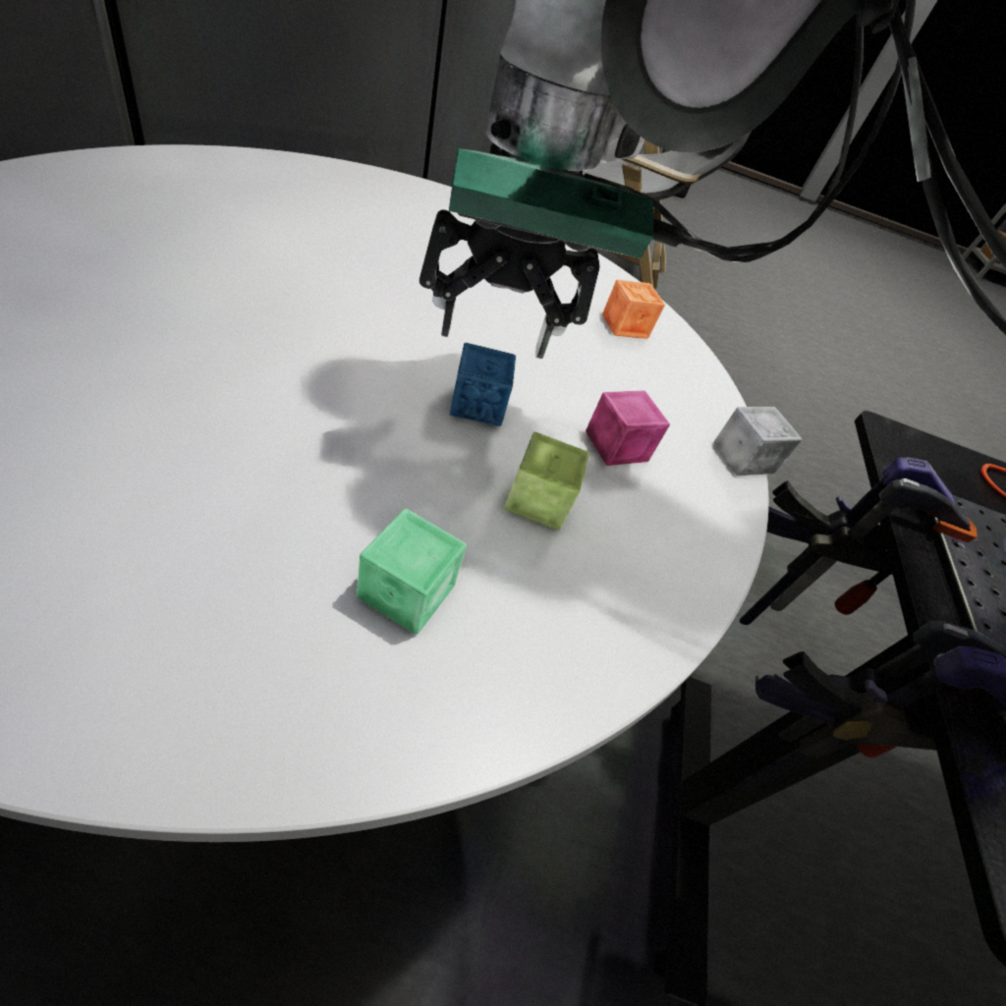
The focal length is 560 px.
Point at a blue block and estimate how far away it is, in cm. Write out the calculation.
Location: (482, 380)
Edges: (475, 421), (491, 348)
Apparent size = √((491 − 475)² + (421 − 348)²) = 75 px
True size ≈ 7.5 cm
Depth = focal length × true size ÷ apparent size = 560 × 7.5 ÷ 75 = 56.0 cm
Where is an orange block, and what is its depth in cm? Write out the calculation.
Location: (629, 315)
Edges: (622, 336), (644, 283)
Apparent size = √((644 − 622)² + (336 − 283)²) = 57 px
True size ≈ 8.1 cm
Depth = focal length × true size ÷ apparent size = 560 × 8.1 ÷ 57 = 79.6 cm
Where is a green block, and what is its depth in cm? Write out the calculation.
Location: (413, 582)
Edges: (380, 612), (435, 525)
Apparent size = √((435 − 380)² + (612 − 525)²) = 103 px
True size ≈ 7.4 cm
Depth = focal length × true size ÷ apparent size = 560 × 7.4 ÷ 103 = 40.2 cm
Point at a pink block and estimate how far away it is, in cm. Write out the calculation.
Location: (635, 438)
Edges: (585, 430), (669, 424)
Apparent size = √((669 − 585)² + (430 − 424)²) = 84 px
True size ≈ 8.9 cm
Depth = focal length × true size ÷ apparent size = 560 × 8.9 ÷ 84 = 59.3 cm
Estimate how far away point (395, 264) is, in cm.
75.2
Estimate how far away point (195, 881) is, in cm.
86.4
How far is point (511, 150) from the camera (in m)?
0.389
